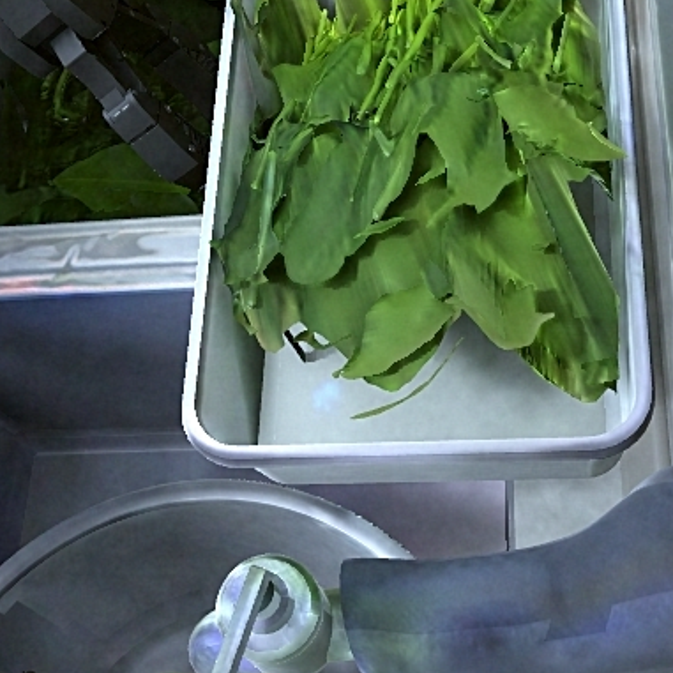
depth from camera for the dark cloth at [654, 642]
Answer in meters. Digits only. 0.276
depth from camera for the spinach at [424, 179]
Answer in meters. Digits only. 0.501
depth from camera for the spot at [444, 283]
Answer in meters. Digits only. 0.501
